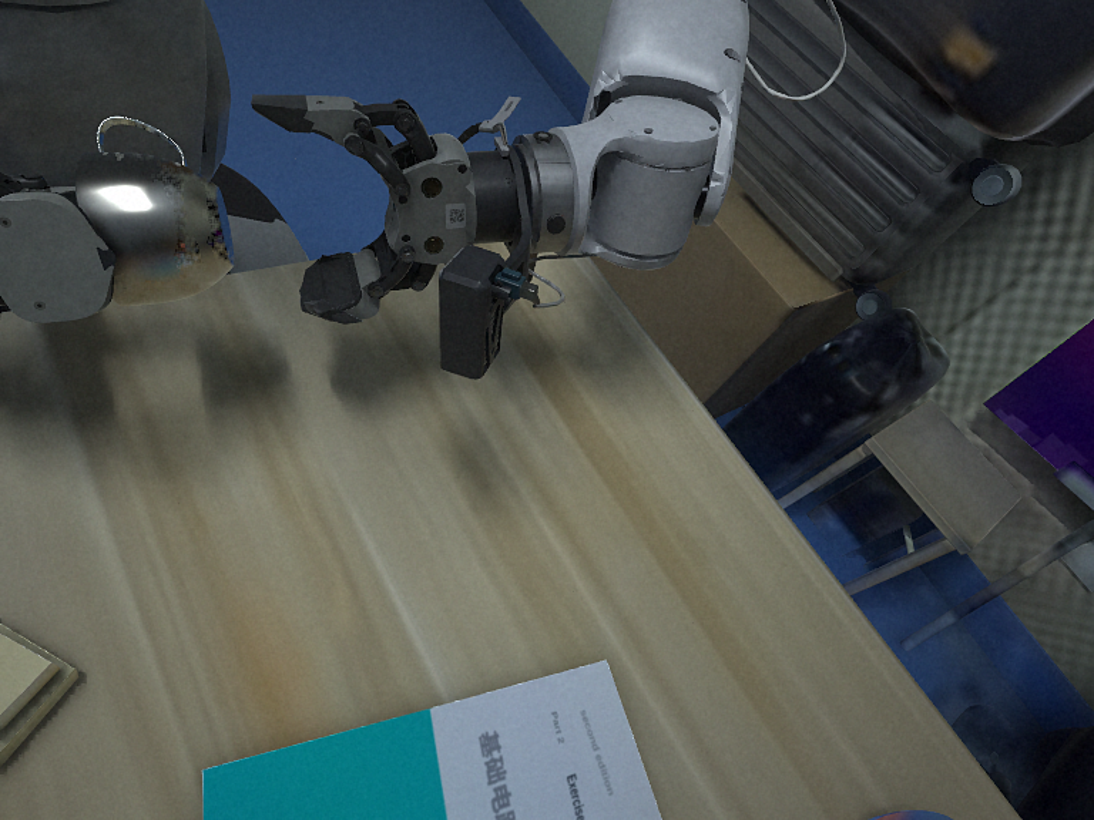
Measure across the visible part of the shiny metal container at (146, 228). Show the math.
Actual size: about 11.0 cm
Edges: (118, 116), (186, 298)
Size in pixels = sqrt((186 - 118)^2 + (298 - 116)^2) = 194 px
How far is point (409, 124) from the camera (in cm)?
33.8
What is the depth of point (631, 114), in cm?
38.8
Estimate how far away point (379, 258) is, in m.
0.400
